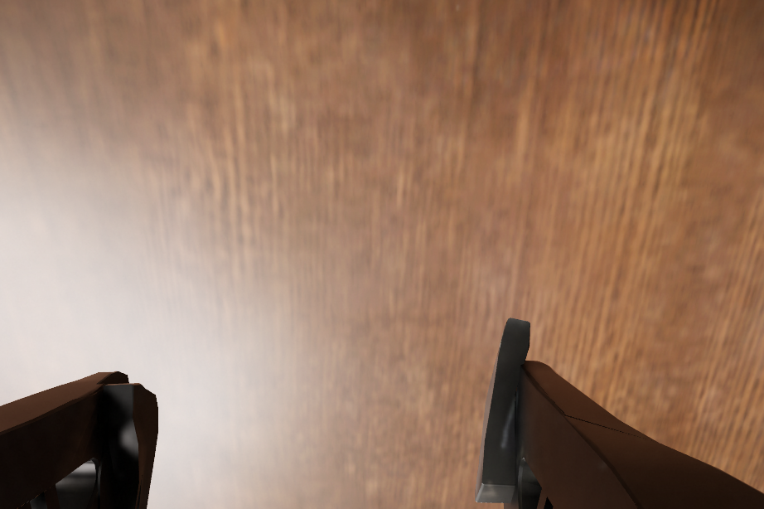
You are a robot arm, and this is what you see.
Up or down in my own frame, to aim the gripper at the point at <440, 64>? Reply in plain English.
In the tool frame, pointing straight at the point at <440, 64> requires the gripper to move up.

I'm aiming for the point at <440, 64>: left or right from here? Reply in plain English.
The point at <440, 64> lies to the gripper's right.

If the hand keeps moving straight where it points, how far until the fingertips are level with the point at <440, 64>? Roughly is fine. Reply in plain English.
Moving straight along its axis, the tool tip reaches the level of the point at <440, 64> after 8 centimetres.

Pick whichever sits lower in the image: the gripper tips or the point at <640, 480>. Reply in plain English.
The point at <640, 480> is lower in the image.

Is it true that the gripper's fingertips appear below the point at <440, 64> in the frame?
Yes.

